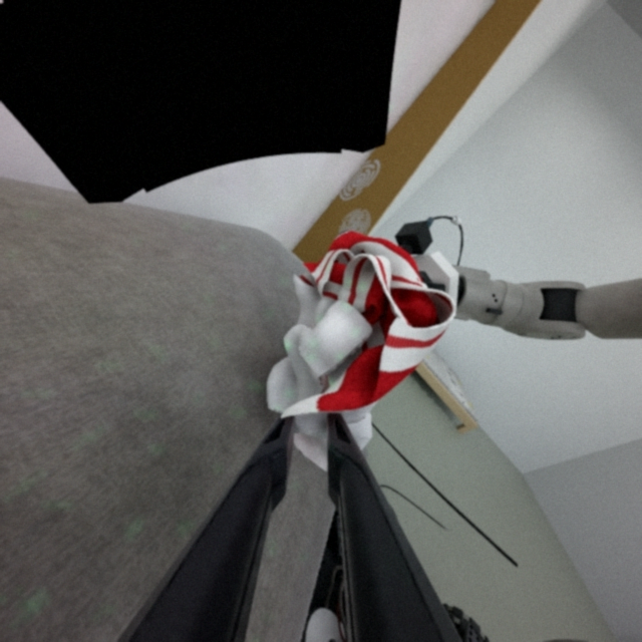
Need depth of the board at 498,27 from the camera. 686mm
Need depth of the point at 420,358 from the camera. 97mm
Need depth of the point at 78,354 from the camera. 138mm
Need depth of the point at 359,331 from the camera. 118mm
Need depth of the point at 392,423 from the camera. 1193mm
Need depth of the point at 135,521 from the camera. 114mm
